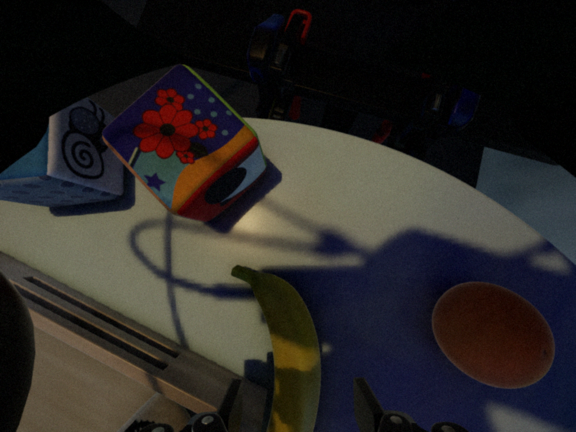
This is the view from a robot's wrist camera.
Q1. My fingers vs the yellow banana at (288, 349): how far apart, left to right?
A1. Left by 0.6 centimetres

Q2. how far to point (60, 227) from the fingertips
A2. 25.4 centimetres

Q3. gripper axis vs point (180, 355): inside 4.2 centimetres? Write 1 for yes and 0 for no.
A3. 0

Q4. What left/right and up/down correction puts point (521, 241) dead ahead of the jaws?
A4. Right by 20.8 centimetres / up by 9.3 centimetres

